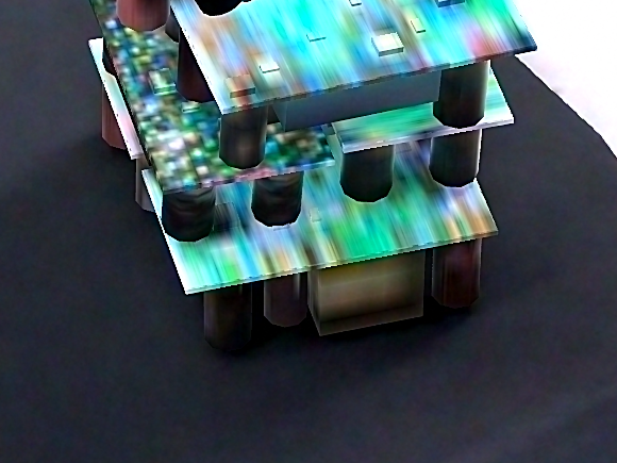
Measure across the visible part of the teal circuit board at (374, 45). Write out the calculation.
Real size ≈ 6.5 cm
Edge pixels: (176, 85), (522, 17)
Apparent size = √((522 − 176)² + (85 − 17)²) = 353 px
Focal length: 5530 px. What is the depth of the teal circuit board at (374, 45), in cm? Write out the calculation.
Distance = focal length × real size / apparent size = 5530 × 6.5 / 353 = 101.8 cm
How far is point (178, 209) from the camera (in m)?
1.036
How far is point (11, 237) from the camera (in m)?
1.076
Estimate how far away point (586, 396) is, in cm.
105.2
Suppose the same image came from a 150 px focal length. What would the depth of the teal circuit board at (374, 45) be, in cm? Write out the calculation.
Distance = focal length × real size / apparent size = 150 × 6.5 / 353 = 2.8 cm
